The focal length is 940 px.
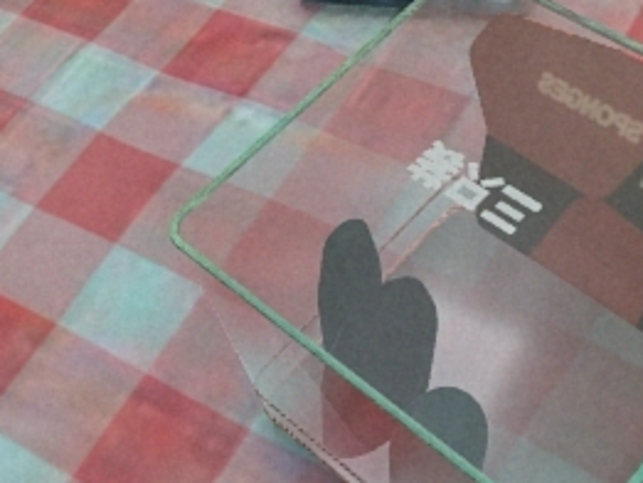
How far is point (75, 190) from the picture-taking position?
277mm

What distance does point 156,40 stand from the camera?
310 millimetres

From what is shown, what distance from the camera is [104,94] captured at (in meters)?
0.298

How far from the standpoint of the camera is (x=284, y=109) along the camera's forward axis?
0.289 metres

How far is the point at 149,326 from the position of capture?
24.9 cm

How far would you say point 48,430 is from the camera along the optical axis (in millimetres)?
234

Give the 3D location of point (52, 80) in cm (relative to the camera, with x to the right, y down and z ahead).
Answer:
(-8.8, -5.3, 30.3)

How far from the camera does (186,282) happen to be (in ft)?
0.841

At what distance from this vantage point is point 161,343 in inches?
9.69

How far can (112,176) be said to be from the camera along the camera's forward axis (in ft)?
0.916
